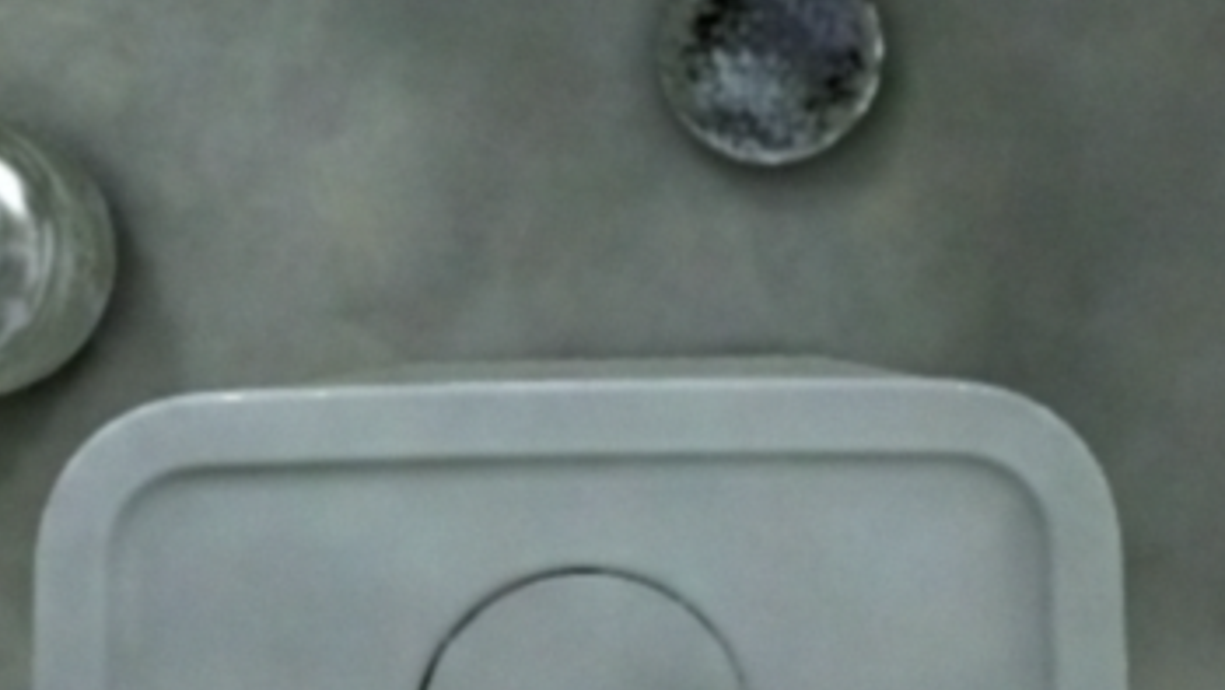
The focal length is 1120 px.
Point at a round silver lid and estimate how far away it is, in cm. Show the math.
Position in the image: (740, 22)
Endpoints: (658, 52), (882, 52)
Span in pixels = 882 - 658 = 224 px
Real span: about 6.3 cm
Depth = focal length * real span / span in pixels = 1120 * 6.3 / 224 = 31.5 cm
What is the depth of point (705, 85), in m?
0.319
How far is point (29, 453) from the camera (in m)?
0.326
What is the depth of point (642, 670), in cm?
16.7
